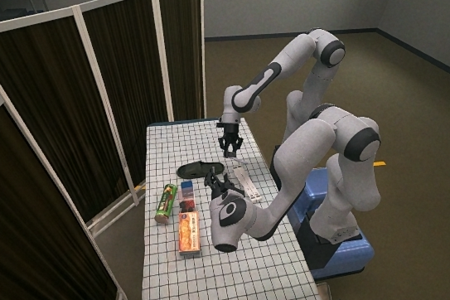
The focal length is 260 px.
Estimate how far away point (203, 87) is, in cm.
210.3
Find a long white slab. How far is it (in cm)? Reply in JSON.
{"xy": [241, 171], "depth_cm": 147.4}
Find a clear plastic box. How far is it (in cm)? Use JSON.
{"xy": [188, 204], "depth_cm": 123.4}
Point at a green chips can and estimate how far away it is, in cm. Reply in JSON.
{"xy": [168, 204], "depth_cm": 125.8}
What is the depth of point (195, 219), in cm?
121.4
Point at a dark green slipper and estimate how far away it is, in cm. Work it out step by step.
Pixel: (186, 171)
Edge pixels: (176, 173), (222, 164)
Size in the image = √((222 - 176)² + (173 - 164)²) = 47 px
True size ≈ 27.2 cm
Distance from the camera = focal length · true size / size in the image = 260 · 27.2 / 47 = 150.5 cm
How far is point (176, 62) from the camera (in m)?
1.827
